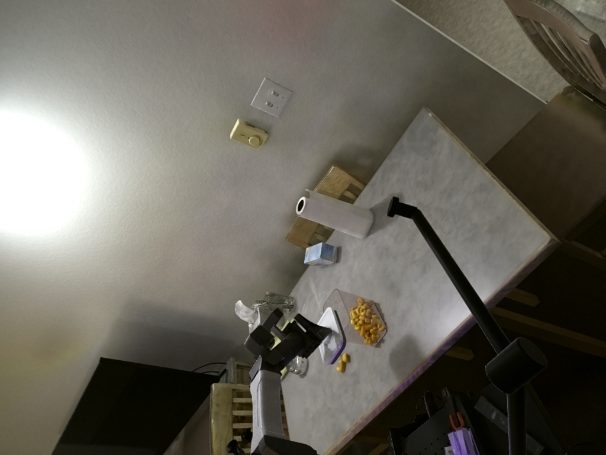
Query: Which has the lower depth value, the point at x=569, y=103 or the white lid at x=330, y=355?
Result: white lid at x=330, y=355
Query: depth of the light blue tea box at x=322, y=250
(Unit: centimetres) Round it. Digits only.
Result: 174
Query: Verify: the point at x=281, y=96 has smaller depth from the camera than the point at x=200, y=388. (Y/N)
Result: Y
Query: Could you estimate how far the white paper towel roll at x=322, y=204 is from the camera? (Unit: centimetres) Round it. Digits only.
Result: 152
